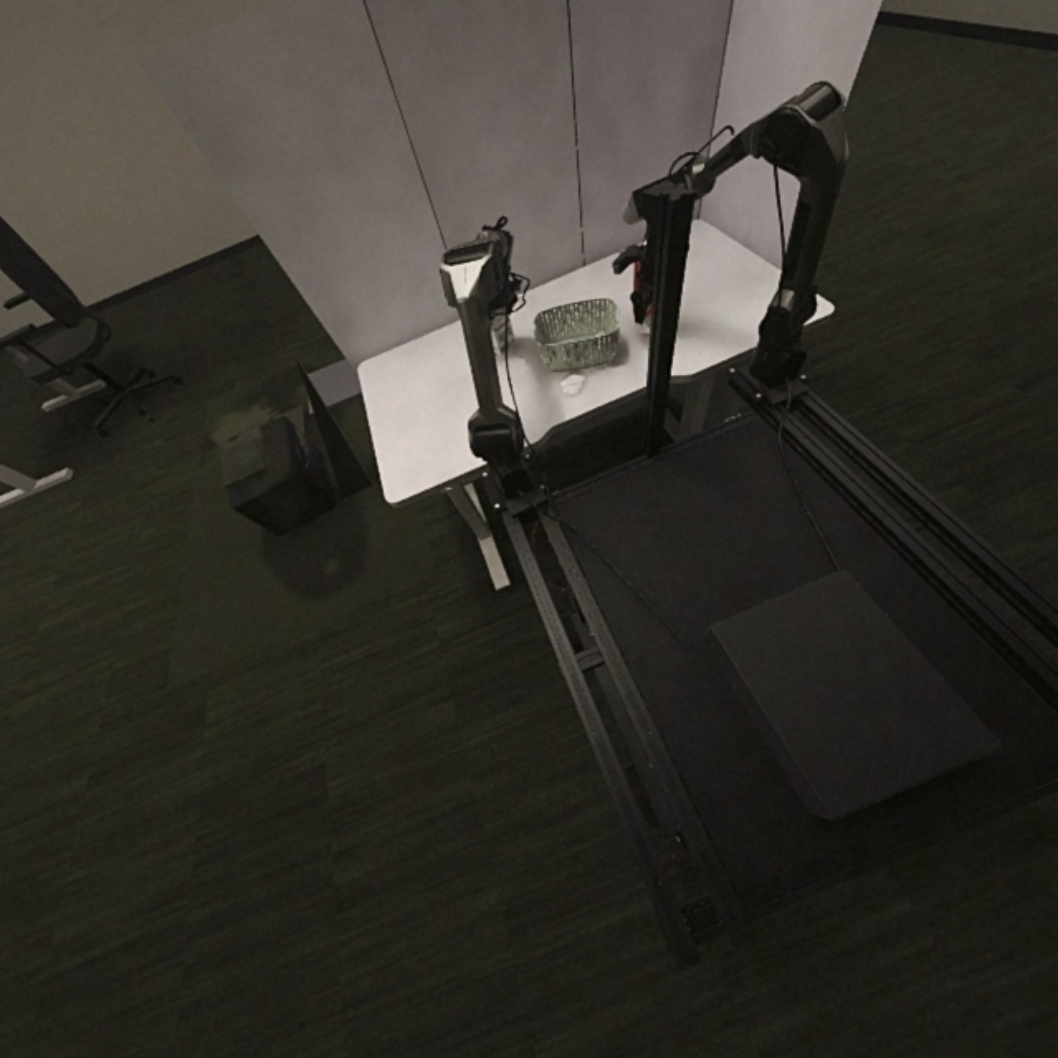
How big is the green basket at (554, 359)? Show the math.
Physical span ≈ 21.8 cm
Opposite edges: (535, 342), (619, 328)
Apparent span = sqrt((619 - 535)^2 + (342 - 328)^2) = 85 px
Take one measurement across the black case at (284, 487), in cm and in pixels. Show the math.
Physical span ≈ 51.9 cm
Opposite edges: (261, 526), (312, 443)
Apparent span = sqrt((312 - 261)^2 + (526 - 443)^2) = 97 px
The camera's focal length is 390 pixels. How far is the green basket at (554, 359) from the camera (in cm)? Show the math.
Distance = focal length * physical span / apparent span = 390 * 21.8 / 85 = 100.0 cm
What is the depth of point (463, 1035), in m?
1.011
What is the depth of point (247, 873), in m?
1.285
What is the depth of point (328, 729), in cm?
145.8
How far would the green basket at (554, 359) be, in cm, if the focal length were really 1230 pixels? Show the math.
Distance = focal length * physical span / apparent span = 1230 * 21.8 / 85 = 315.5 cm
